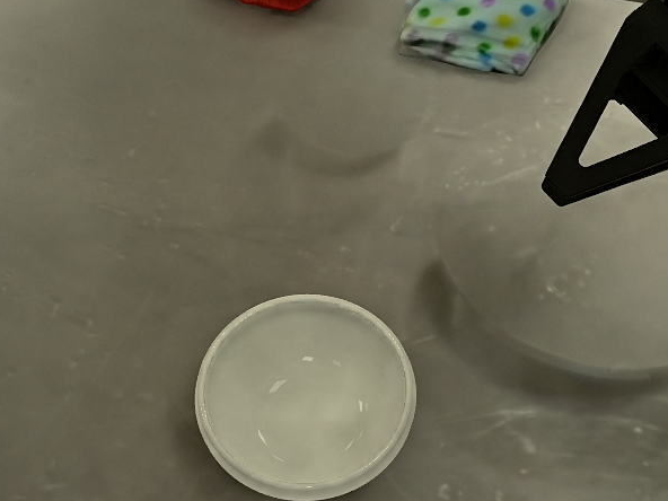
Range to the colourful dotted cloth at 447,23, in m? 0.703
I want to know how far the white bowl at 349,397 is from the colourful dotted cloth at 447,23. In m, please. 0.328
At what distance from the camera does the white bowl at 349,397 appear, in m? 0.533
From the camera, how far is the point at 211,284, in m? 0.592
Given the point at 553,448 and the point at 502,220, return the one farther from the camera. point at 502,220
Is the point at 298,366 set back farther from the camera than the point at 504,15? no
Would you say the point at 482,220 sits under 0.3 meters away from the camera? no
